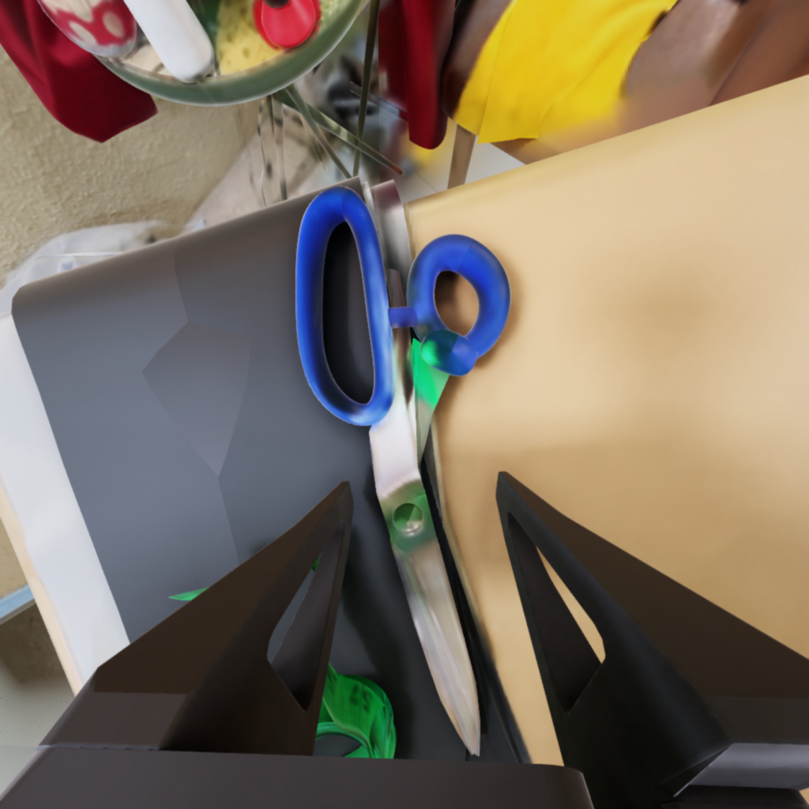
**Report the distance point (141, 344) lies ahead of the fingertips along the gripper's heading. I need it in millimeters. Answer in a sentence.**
In the pointing direction, the distance still to close between the jaws and point (141, 344) is 38 mm.

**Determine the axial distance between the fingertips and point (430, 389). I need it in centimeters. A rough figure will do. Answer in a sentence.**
Projected onto the approach axis, the distance from the fingertips to point (430, 389) comes to 2 cm.

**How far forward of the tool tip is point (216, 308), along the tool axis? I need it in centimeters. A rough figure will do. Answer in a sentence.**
The along-axis distance from the fingertips to point (216, 308) works out to 4 cm.

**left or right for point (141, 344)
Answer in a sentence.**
Compared with the jaws, point (141, 344) is off to the left.

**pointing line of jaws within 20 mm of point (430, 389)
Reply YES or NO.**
NO.

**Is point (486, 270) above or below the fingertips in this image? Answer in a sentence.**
Point (486, 270) appears above the fingertips in the image.

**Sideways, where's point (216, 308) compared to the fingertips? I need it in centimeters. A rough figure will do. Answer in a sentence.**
Taken left-right from the claw, point (216, 308) is located 9 cm left.

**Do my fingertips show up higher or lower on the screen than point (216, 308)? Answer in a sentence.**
In the picture, the fingertips appear lower than point (216, 308).

